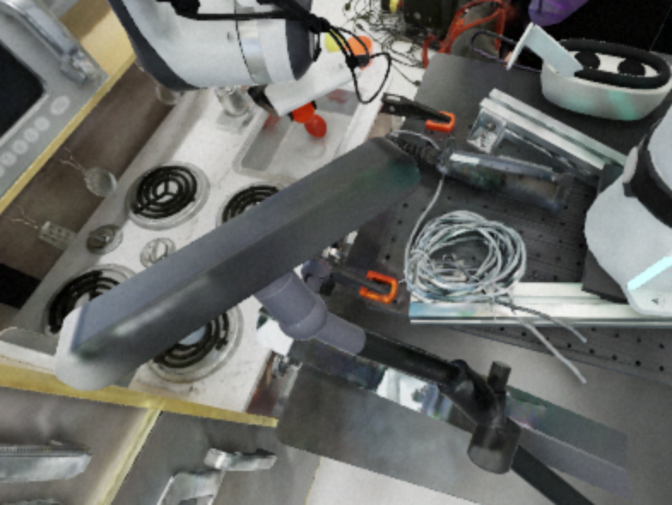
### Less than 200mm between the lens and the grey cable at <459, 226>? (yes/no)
no

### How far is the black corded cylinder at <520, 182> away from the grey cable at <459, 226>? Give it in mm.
93mm

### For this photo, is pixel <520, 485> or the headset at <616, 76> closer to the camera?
pixel <520, 485>

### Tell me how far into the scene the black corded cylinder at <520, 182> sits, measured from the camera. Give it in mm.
462mm

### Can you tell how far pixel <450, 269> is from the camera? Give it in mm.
451mm

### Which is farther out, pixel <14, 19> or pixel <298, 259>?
pixel <14, 19>

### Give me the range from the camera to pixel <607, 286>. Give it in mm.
386mm

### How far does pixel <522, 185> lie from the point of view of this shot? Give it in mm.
461mm

